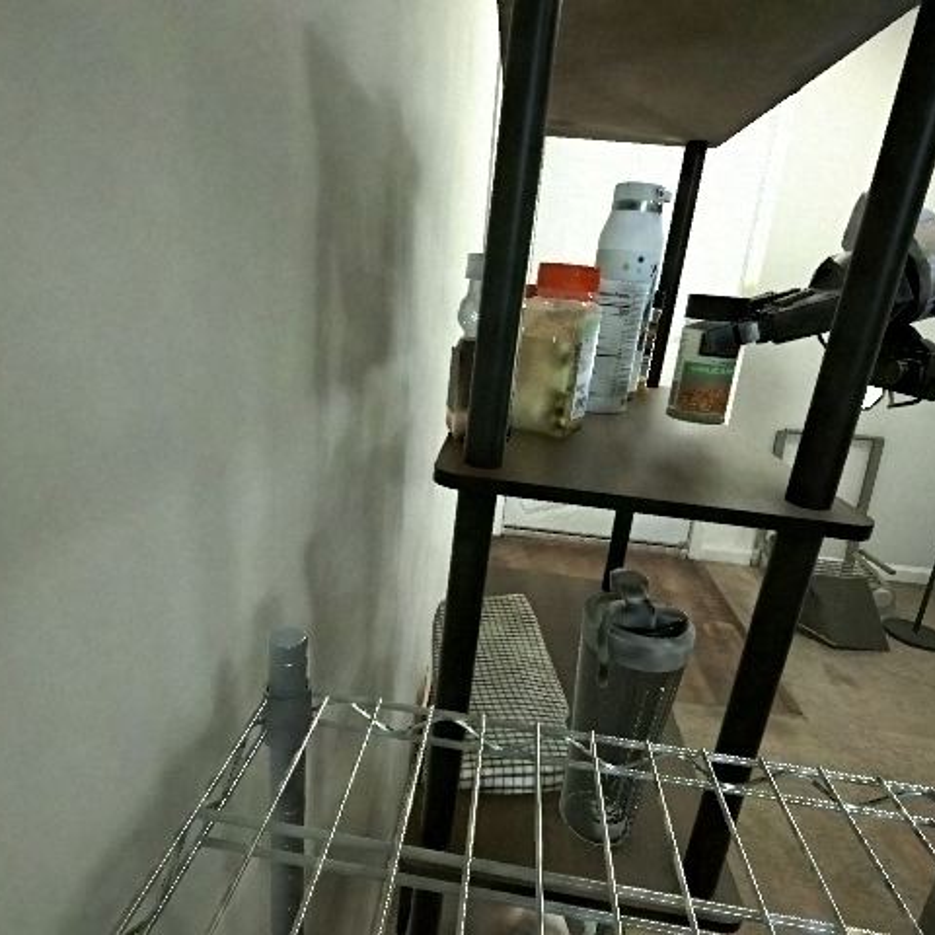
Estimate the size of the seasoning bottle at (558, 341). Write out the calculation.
True span ≈ 12.6 cm
Endpoints: (546, 436), (566, 290)
Apparent span = √((566 - 546)² + (436 - 290)²) = 147 px
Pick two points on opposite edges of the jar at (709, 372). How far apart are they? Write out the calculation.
True span ≈ 5.2 cm
Endpoints: (676, 365), (733, 377)
Apparent span = √((733 - 676)² + (377 - 365)²) = 58 px
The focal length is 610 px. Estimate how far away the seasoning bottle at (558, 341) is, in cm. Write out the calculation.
Depth = focal length · true span / apparent span = 610 · 12.6 / 147 = 52.3 cm
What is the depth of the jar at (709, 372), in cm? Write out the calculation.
Depth = focal length · true span / apparent span = 610 · 5.2 / 58 = 54.7 cm
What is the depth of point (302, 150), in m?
0.41
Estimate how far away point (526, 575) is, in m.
1.06
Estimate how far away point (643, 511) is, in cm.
40.4
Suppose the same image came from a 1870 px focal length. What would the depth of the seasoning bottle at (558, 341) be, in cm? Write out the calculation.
Depth = focal length · true span / apparent span = 1870 · 12.6 / 147 = 160.3 cm
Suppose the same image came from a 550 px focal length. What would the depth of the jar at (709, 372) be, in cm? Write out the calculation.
Depth = focal length · true span / apparent span = 550 · 5.2 / 58 = 49.3 cm
